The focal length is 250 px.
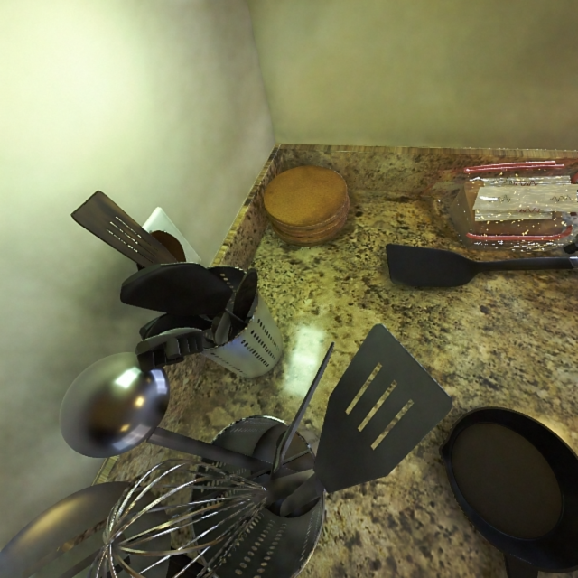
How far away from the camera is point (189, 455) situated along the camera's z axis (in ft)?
1.274

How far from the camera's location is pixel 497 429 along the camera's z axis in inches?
13.43

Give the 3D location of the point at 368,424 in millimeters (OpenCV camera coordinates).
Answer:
(57, 97, 177)

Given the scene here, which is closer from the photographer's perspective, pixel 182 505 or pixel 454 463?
pixel 182 505

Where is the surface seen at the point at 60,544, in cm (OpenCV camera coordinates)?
(-15.4, 17.1, 16.6)

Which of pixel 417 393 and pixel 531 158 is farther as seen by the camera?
pixel 531 158

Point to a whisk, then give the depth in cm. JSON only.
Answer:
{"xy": [274, 487], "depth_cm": 24.8}

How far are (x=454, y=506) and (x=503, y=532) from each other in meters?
0.050

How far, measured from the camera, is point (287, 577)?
0.185m

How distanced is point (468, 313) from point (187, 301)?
45.3 cm

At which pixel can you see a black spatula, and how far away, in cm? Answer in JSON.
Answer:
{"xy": [452, 265], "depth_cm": 47.2}

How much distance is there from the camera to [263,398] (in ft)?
1.354

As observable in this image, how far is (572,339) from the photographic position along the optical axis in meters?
0.385

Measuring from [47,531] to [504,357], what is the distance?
55.0cm

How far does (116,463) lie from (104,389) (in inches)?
8.20

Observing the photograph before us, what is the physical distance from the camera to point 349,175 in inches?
23.16

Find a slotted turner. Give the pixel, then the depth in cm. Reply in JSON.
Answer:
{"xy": [345, 459], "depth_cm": 18.1}

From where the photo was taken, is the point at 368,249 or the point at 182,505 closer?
the point at 182,505

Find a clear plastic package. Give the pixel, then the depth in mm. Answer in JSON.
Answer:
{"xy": [475, 211], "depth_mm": 445}

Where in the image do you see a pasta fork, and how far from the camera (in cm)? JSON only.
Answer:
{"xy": [174, 340], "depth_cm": 16.4}

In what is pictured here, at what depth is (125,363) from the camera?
197mm

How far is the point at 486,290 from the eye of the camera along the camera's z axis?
0.444 metres

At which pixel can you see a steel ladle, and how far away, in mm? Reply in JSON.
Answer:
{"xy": [107, 389], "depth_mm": 181}
